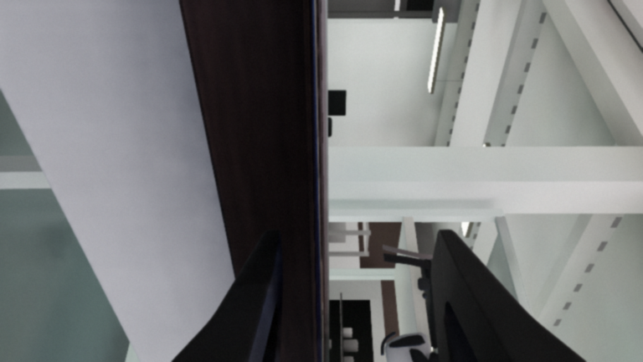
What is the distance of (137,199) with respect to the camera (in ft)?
0.596

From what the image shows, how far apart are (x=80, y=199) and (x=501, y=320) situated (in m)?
0.143

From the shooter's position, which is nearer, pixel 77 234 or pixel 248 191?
pixel 248 191

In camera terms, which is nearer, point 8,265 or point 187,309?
point 187,309

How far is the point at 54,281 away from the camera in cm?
157.8

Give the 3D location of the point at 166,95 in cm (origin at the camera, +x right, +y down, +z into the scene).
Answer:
(-4.2, -2.3, 15.2)

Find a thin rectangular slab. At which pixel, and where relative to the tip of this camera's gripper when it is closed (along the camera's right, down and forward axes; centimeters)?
(323, 206), offset (-0.8, -1.1, -3.5)

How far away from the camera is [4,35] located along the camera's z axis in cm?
13.9

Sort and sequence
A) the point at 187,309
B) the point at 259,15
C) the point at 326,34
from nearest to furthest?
the point at 326,34 < the point at 259,15 < the point at 187,309

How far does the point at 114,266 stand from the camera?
209 mm

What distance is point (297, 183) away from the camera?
0.129 m

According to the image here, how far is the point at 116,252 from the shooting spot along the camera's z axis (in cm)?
20.2

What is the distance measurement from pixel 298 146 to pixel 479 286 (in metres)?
0.047

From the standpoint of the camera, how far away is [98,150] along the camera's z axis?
0.546 ft

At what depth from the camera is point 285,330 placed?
0.177 m

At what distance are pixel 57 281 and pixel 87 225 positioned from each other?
1575 mm

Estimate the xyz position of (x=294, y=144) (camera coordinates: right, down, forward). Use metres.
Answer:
(-0.006, -0.008, 0.120)

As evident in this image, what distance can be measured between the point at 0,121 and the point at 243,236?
139.0 centimetres
